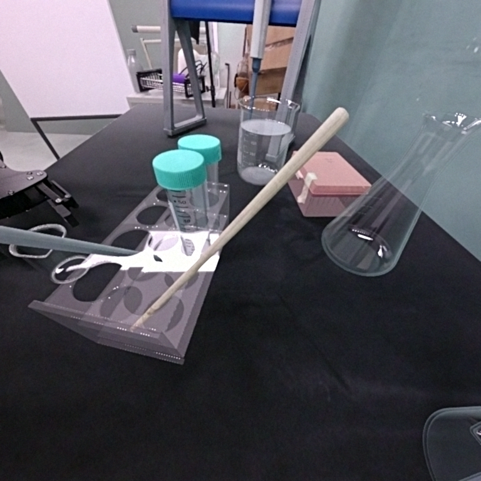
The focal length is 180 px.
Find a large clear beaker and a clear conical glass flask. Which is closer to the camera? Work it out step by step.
Large clear beaker: at (262, 129), depth ≈ 26.3 cm
Clear conical glass flask: at (383, 214), depth ≈ 16.7 cm
Comparison: 16.7 < 26.3
Closer: clear conical glass flask
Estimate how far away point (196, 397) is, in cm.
13.2
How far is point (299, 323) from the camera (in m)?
0.17
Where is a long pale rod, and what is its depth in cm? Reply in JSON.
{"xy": [341, 115], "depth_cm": 5.2}
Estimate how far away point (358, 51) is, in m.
0.83
